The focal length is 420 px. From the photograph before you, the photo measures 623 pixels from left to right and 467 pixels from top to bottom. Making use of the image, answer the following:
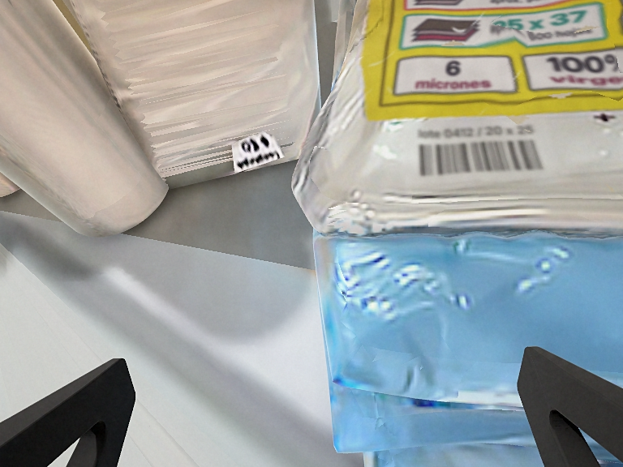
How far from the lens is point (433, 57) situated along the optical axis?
19.9cm

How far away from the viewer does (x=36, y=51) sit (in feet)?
0.717

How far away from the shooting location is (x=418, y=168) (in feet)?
0.582

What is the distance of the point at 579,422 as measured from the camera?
0.270ft

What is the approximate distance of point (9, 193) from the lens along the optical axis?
365 mm

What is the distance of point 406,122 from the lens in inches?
7.46

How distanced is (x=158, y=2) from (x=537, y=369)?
0.767 feet

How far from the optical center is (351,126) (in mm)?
195

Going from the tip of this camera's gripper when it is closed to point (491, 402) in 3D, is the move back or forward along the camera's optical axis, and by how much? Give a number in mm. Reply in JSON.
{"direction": "forward", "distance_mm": 40}

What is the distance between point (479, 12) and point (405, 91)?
0.214ft

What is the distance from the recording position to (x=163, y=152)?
302 mm

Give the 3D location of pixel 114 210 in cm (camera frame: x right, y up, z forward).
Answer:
(-14.1, 1.7, 30.0)

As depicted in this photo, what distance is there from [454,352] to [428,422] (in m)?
0.046

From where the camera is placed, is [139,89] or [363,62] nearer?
[363,62]

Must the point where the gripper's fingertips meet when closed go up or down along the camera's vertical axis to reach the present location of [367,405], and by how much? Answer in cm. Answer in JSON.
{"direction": "down", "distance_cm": 3.7}

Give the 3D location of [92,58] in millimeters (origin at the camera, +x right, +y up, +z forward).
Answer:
(-138, 110, 264)

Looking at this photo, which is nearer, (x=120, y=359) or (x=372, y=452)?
(x=120, y=359)

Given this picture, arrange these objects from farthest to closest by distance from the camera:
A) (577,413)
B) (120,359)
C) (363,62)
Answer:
(363,62), (120,359), (577,413)

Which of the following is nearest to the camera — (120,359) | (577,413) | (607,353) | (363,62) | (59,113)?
(577,413)

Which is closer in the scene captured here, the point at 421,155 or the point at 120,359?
the point at 120,359

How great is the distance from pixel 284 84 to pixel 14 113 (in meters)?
0.151

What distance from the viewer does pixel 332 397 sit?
0.607 feet

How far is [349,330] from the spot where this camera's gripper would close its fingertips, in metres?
0.043

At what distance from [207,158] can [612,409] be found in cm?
28.5

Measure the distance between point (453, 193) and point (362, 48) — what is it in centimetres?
9.8

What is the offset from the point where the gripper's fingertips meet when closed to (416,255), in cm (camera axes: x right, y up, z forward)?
(3.7, 2.7, 5.4)

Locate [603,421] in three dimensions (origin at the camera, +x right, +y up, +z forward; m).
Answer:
(0.053, -0.034, 0.076)
